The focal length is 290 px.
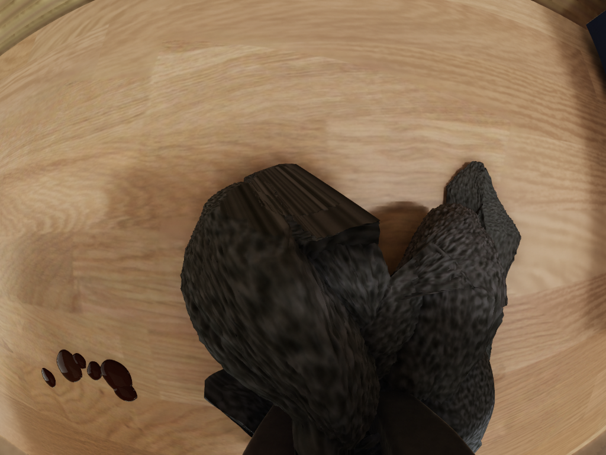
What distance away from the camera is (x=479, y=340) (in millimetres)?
76

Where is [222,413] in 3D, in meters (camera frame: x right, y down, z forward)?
(-0.045, 0.104, 0.133)

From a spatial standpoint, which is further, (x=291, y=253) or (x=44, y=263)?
(x=44, y=263)

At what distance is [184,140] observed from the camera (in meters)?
0.134

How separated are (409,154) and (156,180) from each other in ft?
0.427

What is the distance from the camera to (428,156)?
13.5 centimetres

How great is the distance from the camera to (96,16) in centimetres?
13.5

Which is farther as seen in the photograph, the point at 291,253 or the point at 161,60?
the point at 161,60

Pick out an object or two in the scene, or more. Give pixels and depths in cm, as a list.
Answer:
- dark grey cloth (334, 321): 6.0 cm
- spill drop (109, 371): 13.1 cm

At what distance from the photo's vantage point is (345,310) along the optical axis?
66 mm

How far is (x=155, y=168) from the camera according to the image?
0.134 meters

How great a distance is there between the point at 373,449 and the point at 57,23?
1.119 ft

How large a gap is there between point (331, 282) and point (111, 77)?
0.589 ft

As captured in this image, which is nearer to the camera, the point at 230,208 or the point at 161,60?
the point at 230,208

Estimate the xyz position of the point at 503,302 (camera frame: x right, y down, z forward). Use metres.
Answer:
(0.072, 0.027, 0.083)

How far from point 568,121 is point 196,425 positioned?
323mm

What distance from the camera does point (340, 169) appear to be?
0.442 ft

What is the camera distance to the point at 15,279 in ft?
0.436
